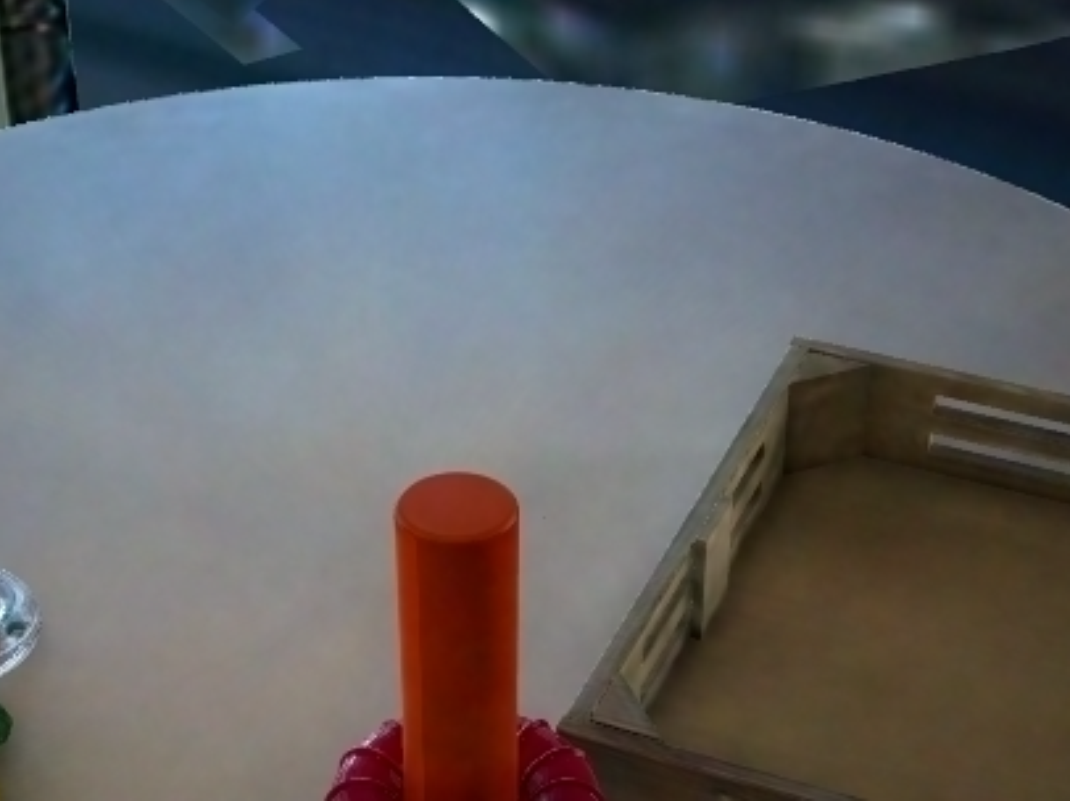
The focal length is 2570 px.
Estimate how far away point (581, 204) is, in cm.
134.2
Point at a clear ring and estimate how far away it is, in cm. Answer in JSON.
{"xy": [1, 615], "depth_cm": 102.3}
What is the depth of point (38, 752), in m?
0.997
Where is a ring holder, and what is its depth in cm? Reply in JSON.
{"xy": [459, 715], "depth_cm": 82.1}
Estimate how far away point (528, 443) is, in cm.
116.2
